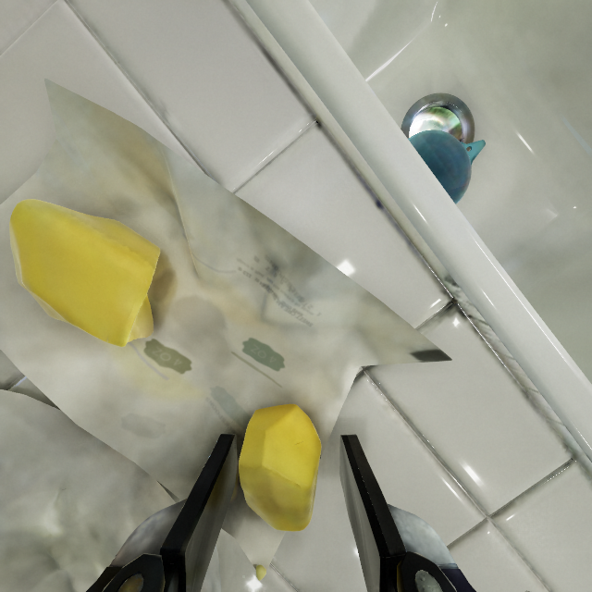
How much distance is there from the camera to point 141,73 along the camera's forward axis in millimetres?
82

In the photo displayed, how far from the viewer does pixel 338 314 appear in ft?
0.22

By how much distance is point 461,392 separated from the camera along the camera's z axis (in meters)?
0.09

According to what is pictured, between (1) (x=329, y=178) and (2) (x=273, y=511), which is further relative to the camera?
(1) (x=329, y=178)

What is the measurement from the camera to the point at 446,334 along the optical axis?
9.2cm

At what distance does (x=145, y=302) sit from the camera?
0.277 feet

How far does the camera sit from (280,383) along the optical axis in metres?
0.09

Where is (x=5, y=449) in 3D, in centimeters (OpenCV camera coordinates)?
(-13.6, 7.2, 8.5)

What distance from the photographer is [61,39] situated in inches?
3.16

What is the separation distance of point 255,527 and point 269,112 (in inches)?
7.05

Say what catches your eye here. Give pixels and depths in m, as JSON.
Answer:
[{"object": "yellow chunk", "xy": [288, 456], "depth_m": 0.066}]

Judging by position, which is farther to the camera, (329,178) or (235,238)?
(329,178)

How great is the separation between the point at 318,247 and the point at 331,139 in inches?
1.97

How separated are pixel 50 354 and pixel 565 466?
0.26m

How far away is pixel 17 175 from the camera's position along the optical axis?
84 millimetres

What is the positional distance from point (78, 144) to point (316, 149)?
88 millimetres

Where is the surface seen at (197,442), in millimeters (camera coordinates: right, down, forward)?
(-45, 68, 84)
